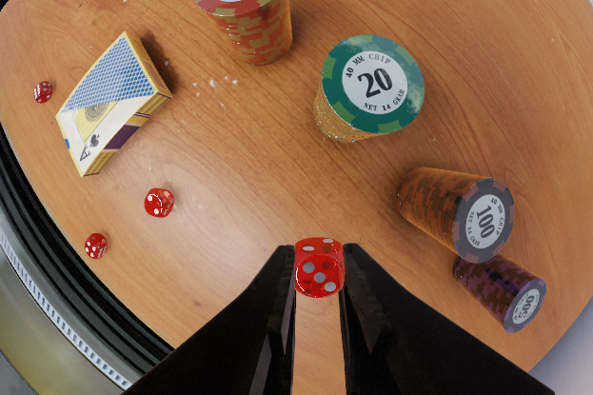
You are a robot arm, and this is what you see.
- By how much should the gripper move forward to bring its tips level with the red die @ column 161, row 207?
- 5.9 centimetres
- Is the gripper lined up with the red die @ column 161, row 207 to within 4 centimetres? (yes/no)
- No
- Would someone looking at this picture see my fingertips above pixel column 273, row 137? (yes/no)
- No
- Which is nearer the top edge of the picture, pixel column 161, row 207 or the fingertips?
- Pixel column 161, row 207
